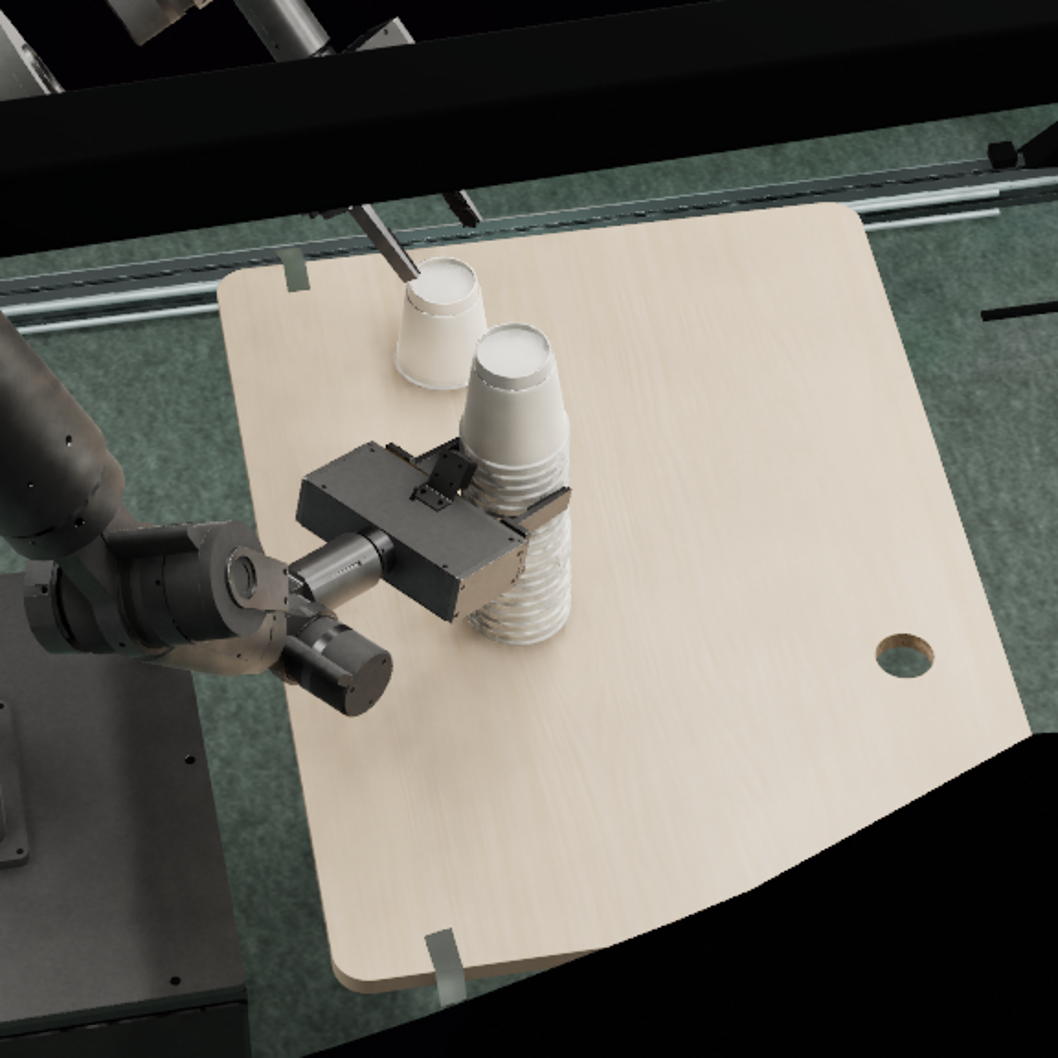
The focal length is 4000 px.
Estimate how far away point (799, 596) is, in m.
3.354
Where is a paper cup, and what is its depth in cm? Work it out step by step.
Position in the image: (515, 436)
Edges: (514, 323), (514, 469)
Apparent span = 469 − 323 = 146 px
Actual span ≈ 11.6 cm
Distance from the camera = focal length × actual span / apparent span = 4000 × 11.6 / 146 = 317.8 cm
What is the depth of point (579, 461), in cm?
345.0
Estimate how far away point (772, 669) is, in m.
3.299
